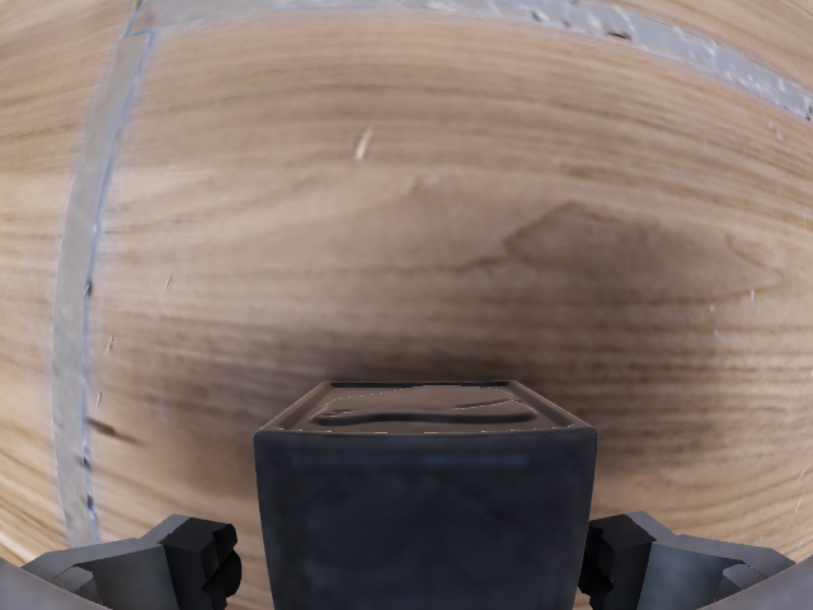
How much more must the gripper move forward for its fingers to be level with the point at (x=530, y=343)?
(a) 1.5 centimeters
(b) 3.2 centimeters
-> (b)
In the gripper's frame of reference, is the point at (x=530, y=343) up or down from the jaws' axis, and how much?
(a) 4.6 centimeters down
(b) 4.6 centimeters up
-> (b)
Measure the sideways offset of the point at (x=524, y=122) from the jaws.
(a) 3.5 centimeters to the right
(b) 3.5 centimeters to the left
-> (a)
In the image from the wrist camera, what shift lines the gripper up on the point at (x=712, y=38)?
(a) 12.8 centimeters to the left and 16.9 centimeters up
(b) 12.8 centimeters to the right and 16.9 centimeters up
(c) 12.8 centimeters to the left and 16.9 centimeters down
(d) 12.8 centimeters to the right and 16.9 centimeters down
-> (b)
to reach the point at (x=530, y=343) do the jaws go right?
(a) Yes
(b) No
-> (a)
Need depth of the point at (x=524, y=122) from the camera.
(a) 11.5 centimeters
(b) 23.1 centimeters
-> (a)
How far does the TCP still need to travel forward to reach the level of the point at (x=712, y=38)?
(a) 2.8 centimeters
(b) 0.9 centimeters
(c) 1.6 centimeters
-> (a)
